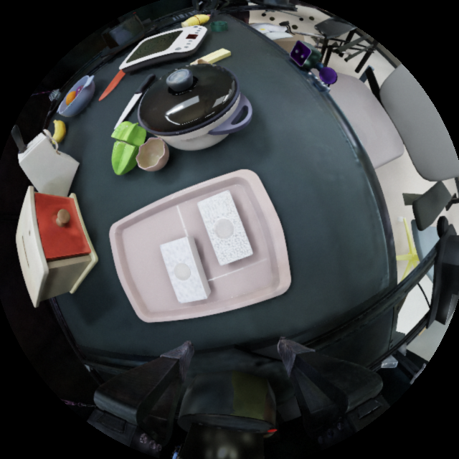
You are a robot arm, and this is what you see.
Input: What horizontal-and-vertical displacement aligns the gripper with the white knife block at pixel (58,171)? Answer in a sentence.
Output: Translate 31.6 cm left and 18.3 cm up.
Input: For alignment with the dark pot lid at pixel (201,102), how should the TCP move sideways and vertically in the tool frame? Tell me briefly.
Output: Approximately 3.0 cm left and 19.9 cm up.
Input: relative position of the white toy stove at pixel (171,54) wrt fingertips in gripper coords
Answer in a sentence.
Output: It's 11.2 cm left, 40.2 cm up and 11.0 cm forward.
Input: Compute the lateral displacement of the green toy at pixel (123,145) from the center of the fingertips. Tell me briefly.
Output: 14.3 cm left or so.
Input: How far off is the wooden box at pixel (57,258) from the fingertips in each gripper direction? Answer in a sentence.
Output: It needs 23.8 cm left, 4.2 cm up and 3.7 cm forward.
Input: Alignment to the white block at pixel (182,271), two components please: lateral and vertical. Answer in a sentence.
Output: The move is 5.6 cm left and 3.2 cm up.
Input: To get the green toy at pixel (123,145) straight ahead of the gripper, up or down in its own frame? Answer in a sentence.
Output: For pointing at the green toy at pixel (123,145), the required vertical shift in the gripper's own frame is up.
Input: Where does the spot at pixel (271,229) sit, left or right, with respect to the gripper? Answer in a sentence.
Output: That's right.
